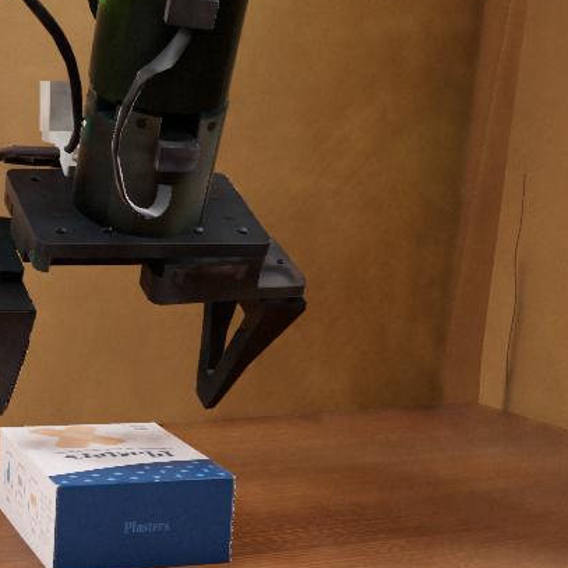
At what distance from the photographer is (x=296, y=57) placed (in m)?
0.834

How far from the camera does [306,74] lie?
841 millimetres

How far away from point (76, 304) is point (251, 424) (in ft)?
0.470

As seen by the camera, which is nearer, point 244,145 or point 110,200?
point 110,200

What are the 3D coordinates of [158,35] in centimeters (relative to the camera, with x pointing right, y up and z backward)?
(-4.7, 9.2, -48.7)

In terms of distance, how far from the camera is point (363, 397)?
0.913 m

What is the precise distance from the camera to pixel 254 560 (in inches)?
22.30

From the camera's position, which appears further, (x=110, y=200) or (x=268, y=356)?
(x=268, y=356)

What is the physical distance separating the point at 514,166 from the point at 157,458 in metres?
0.447

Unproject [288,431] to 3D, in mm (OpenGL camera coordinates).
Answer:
(3, -93, -827)

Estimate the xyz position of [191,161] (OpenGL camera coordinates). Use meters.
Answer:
(-0.036, 0.048, -0.512)

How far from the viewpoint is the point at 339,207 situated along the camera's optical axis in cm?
87.3

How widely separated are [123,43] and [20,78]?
0.858 ft

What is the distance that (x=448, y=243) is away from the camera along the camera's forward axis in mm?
930

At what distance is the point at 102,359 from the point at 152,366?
0.035m

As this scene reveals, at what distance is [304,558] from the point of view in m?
0.573

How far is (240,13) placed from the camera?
500 mm

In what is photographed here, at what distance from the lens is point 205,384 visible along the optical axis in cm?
61.7

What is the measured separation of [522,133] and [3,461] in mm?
471

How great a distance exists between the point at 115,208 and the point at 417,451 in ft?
1.101
